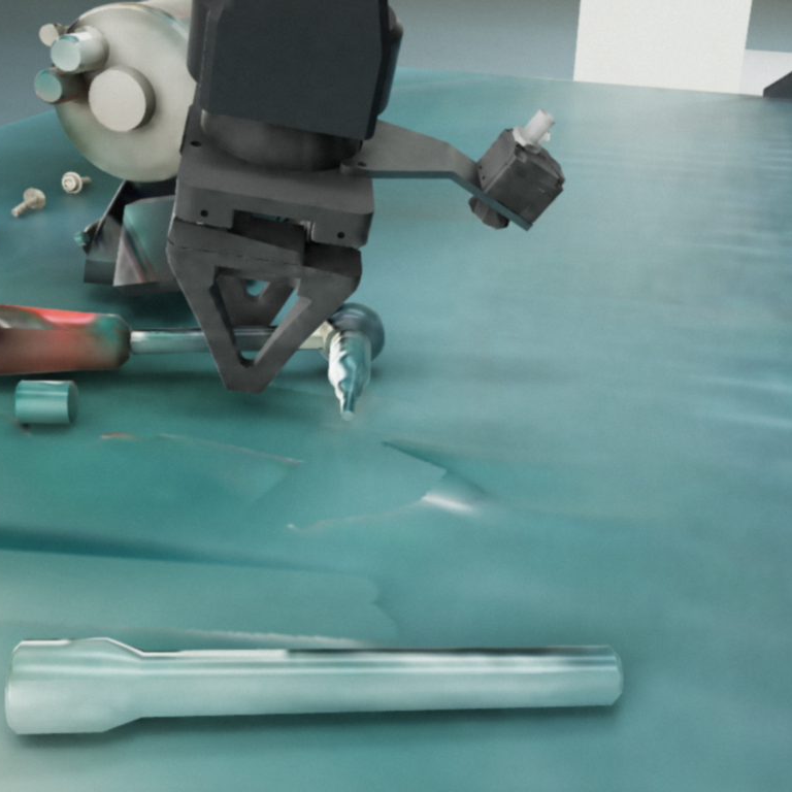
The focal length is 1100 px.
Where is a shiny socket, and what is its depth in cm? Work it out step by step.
Location: (27, 402)
Endpoints: (14, 401), (79, 401)
Span in pixels = 79 - 14 = 65 px
Actual span: about 2.3 cm
Depth = focal length * actual span / span in pixels = 1100 * 2.3 / 65 = 38.9 cm
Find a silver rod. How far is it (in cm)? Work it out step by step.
Location: (117, 681)
Endpoints: (6, 686), (622, 686)
Span in pixels = 622 - 6 = 616 px
Actual span: about 14.7 cm
Depth = focal length * actual span / span in pixels = 1100 * 14.7 / 616 = 26.2 cm
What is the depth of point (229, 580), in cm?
32.8
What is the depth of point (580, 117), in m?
1.084
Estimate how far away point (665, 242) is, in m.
0.688
